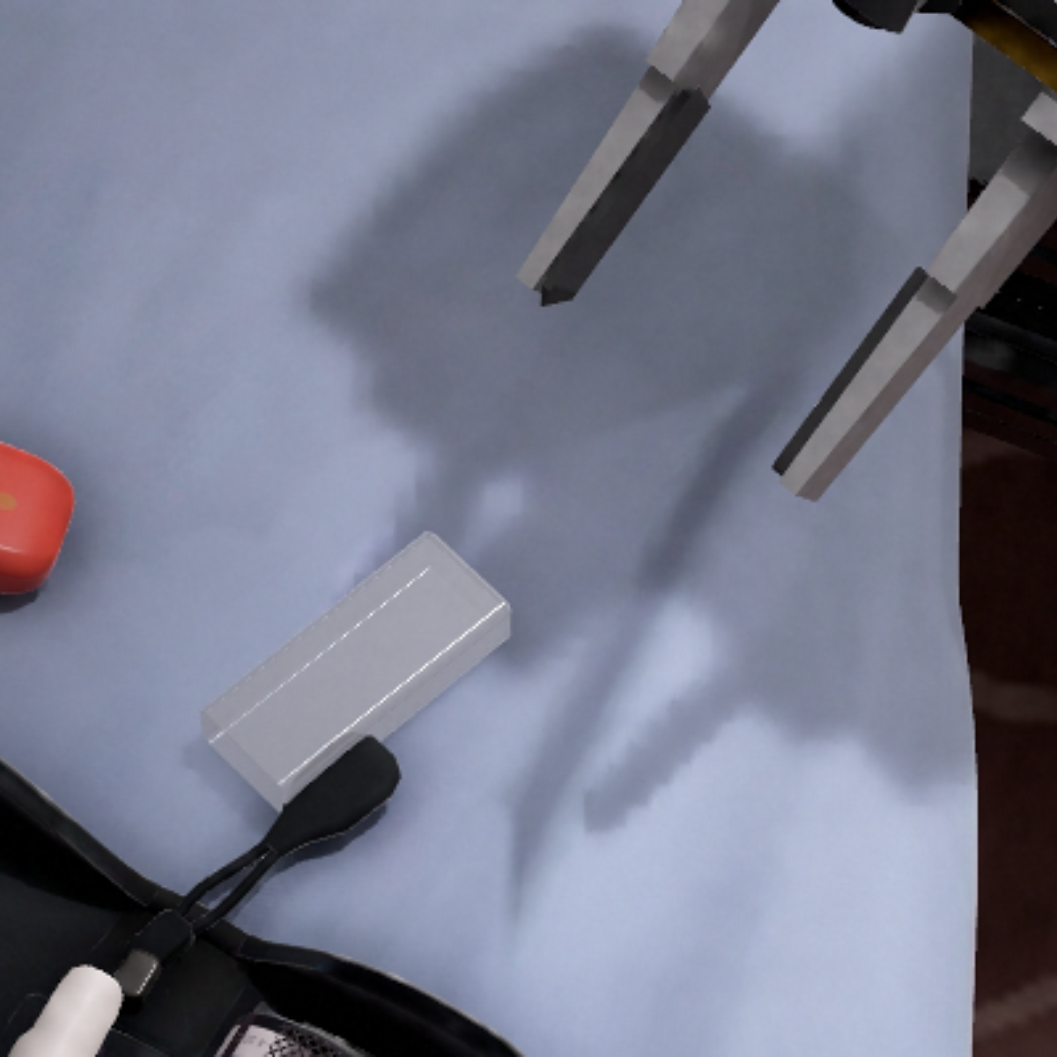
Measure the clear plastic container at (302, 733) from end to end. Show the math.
Actual size ≈ 6.1 cm
Endpoints: (235, 769), (479, 576)
Size in the image = √((479 - 235)² + (769 - 576)²) = 311 px
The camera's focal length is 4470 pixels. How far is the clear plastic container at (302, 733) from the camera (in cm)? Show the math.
Depth = focal length × actual size / size in the image = 4470 × 6.1 / 311 = 87.7 cm
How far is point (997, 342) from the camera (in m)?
1.484
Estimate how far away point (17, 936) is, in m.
0.850
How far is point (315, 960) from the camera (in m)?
0.839
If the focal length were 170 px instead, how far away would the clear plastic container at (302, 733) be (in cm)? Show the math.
Depth = focal length × actual size / size in the image = 170 × 6.1 / 311 = 3.3 cm
